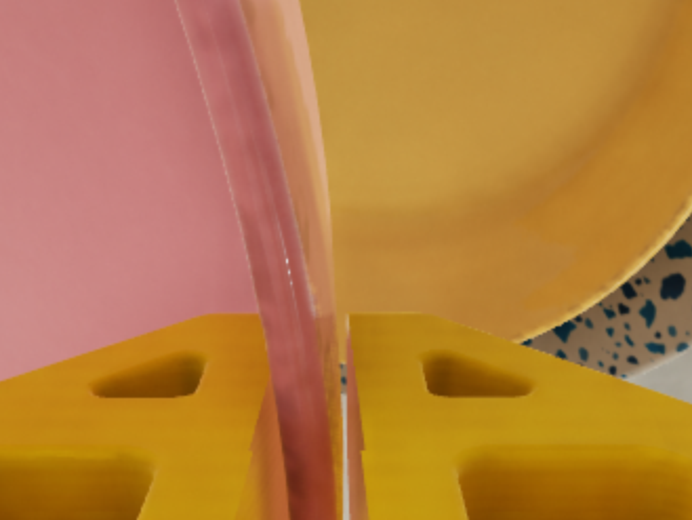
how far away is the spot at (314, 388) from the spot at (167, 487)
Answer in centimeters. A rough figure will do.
1 cm.
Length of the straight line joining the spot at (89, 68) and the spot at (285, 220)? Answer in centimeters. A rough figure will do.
5 cm.
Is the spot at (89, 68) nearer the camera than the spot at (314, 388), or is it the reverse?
The spot at (314, 388).
